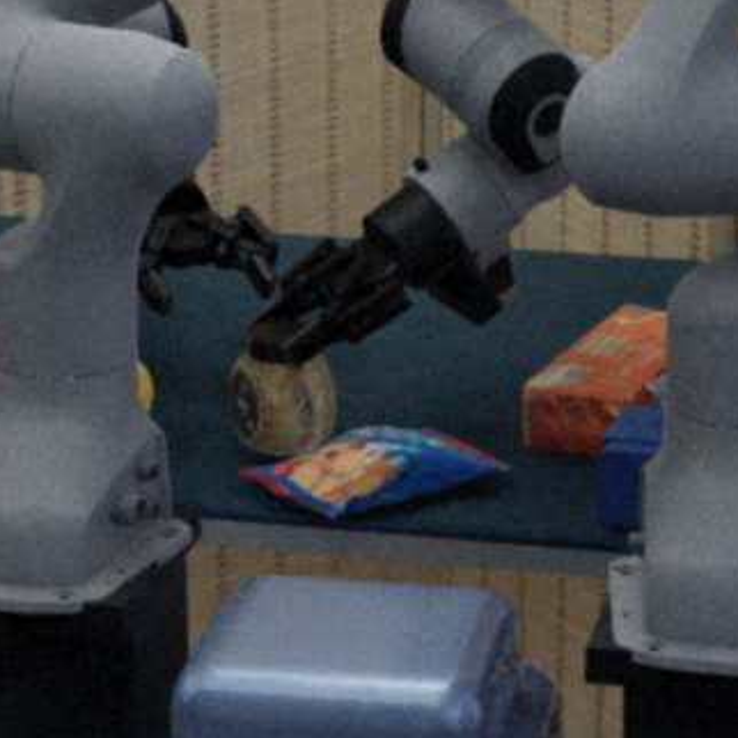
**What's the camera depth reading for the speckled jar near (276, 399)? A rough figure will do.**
2.8 meters.

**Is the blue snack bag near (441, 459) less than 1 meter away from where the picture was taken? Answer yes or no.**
No.

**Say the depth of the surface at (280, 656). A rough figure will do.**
2.4 meters.

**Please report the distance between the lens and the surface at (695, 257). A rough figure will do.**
3.4 meters.

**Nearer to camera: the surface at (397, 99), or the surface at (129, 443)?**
The surface at (129, 443).

